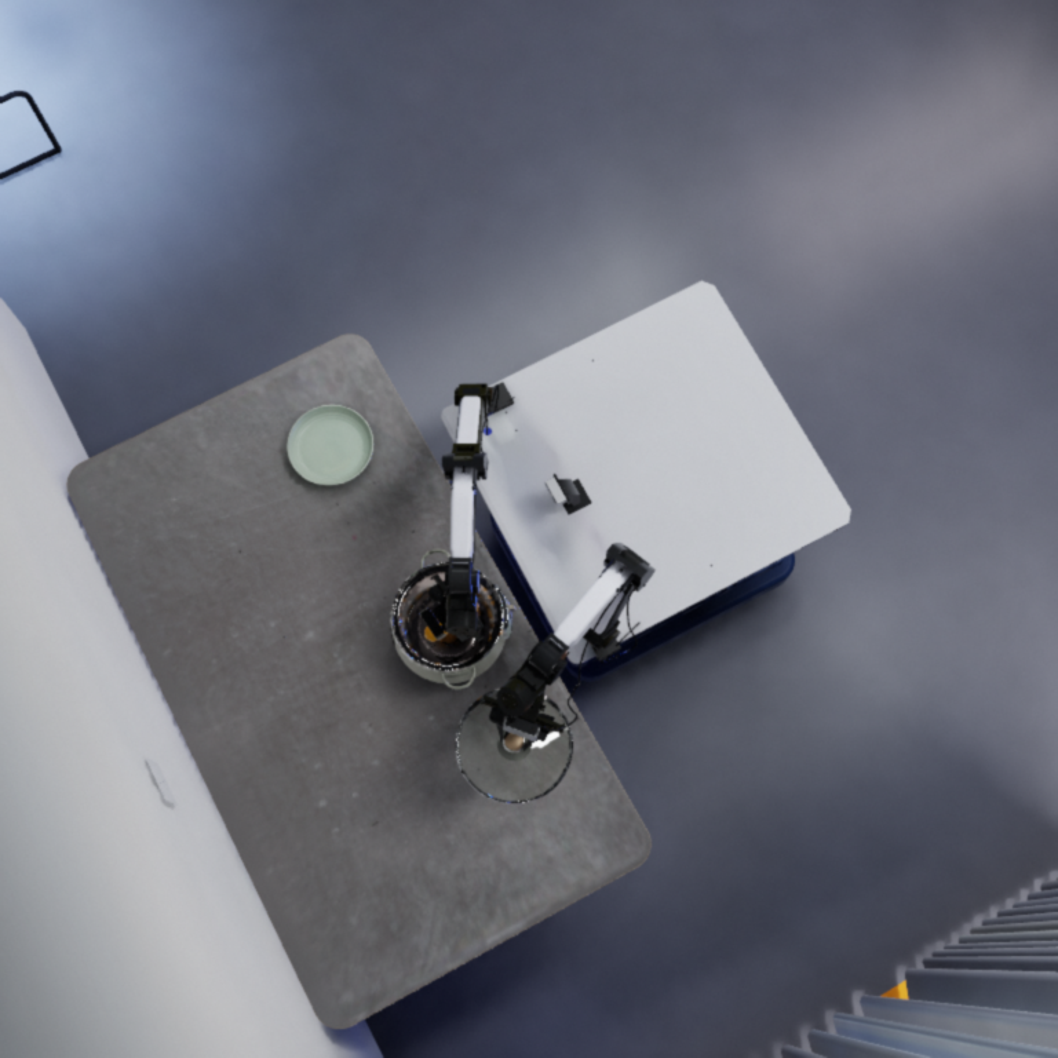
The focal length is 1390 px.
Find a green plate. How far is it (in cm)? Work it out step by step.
Location: (332, 452)
Edges: (286, 444), (373, 444)
Span in pixels = 373 - 286 = 87 px
Actual span ≈ 19.6 cm
Depth = focal length · actual span / span in pixels = 1390 · 19.6 / 87 = 313.1 cm
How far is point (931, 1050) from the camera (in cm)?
266.3
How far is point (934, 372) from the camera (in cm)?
405.0
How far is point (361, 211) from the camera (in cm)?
419.7
